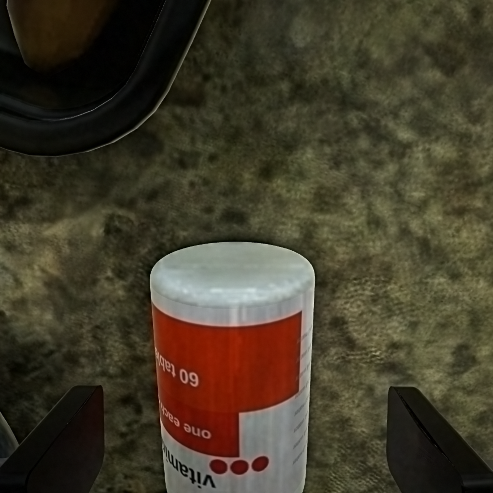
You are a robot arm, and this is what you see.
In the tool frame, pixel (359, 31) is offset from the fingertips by 0.036m right, 0.109m up and 0.029m forward.
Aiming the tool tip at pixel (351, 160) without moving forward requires 0.036m right and 0.070m up.
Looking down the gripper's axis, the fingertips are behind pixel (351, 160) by 0.037m.
